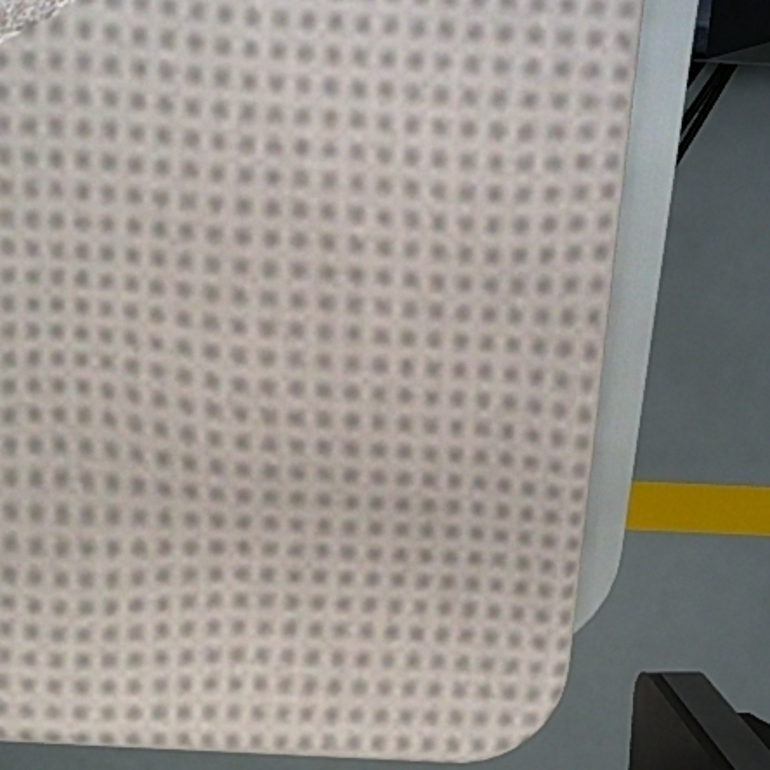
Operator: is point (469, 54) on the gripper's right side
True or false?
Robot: True.
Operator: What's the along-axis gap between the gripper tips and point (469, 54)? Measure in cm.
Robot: About 21.3 centimetres.
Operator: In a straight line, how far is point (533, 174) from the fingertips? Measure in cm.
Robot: My estimate: 23.5 centimetres.
